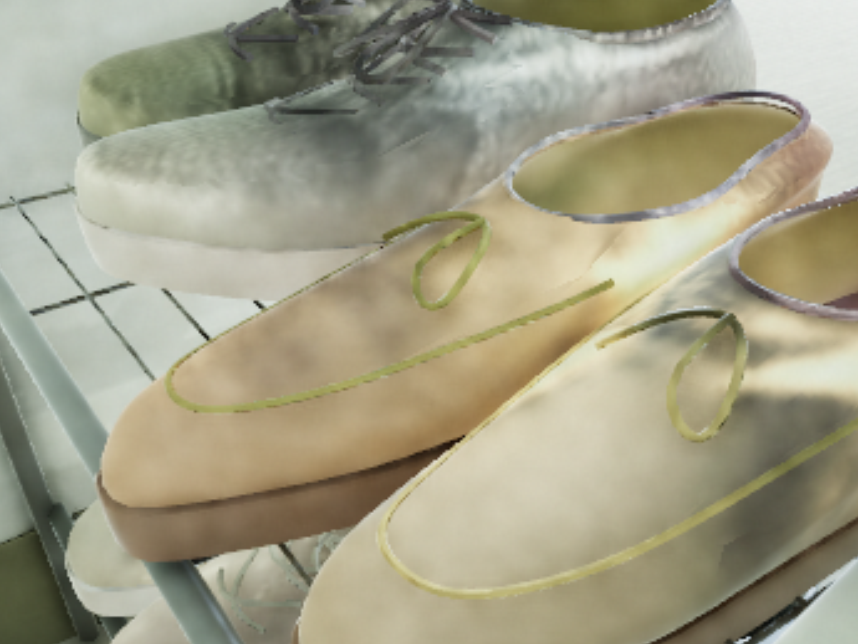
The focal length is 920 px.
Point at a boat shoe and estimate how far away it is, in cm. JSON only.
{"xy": [511, 568], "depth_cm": 21.3}
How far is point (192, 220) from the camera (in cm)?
34.1
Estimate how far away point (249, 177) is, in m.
0.34
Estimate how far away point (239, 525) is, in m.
0.26
